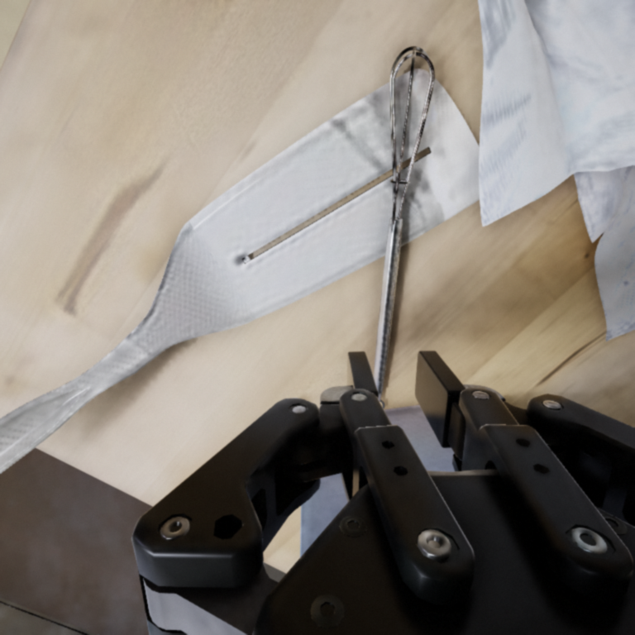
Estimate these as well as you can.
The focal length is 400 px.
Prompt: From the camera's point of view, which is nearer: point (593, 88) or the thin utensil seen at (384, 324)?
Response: Point (593, 88).

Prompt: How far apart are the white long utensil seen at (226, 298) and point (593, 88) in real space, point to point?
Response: 17.2 cm.

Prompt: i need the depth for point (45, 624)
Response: 34.6 cm.

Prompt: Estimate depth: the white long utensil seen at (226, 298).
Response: 19.8 cm.

